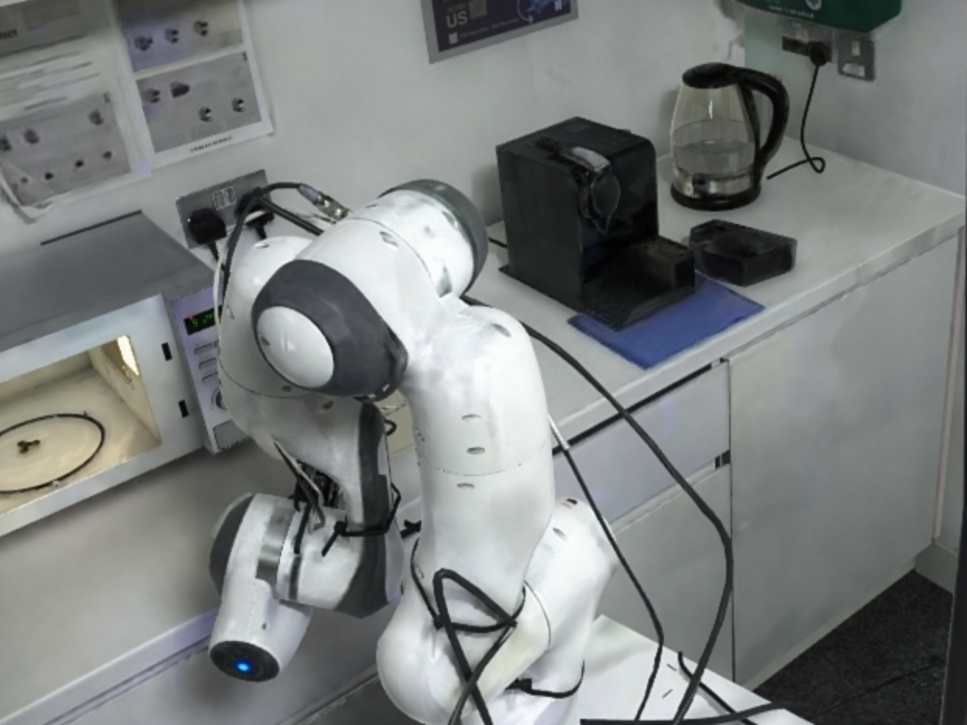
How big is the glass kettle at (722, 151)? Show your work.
Physical size ≈ 26.2 cm
Opposite edges: (710, 211), (741, 67)
Apparent size = √((741 − 710)² + (211 − 67)²) = 147 px
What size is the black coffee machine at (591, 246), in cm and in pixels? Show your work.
Physical size ≈ 34.8 cm
Opposite edges: (545, 127), (623, 326)
Apparent size = √((623 − 545)² + (326 − 127)²) = 214 px
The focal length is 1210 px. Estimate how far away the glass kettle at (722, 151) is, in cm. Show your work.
Depth = focal length × physical size / apparent size = 1210 × 26.2 / 147 = 215.7 cm
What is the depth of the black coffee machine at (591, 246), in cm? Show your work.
Depth = focal length × physical size / apparent size = 1210 × 34.8 / 214 = 196.8 cm
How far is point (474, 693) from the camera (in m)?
0.979
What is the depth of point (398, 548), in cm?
118.9
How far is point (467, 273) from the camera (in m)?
0.964
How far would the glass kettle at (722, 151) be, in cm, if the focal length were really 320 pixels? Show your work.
Depth = focal length × physical size / apparent size = 320 × 26.2 / 147 = 57.0 cm
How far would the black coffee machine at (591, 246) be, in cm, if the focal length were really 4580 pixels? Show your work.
Depth = focal length × physical size / apparent size = 4580 × 34.8 / 214 = 744.8 cm
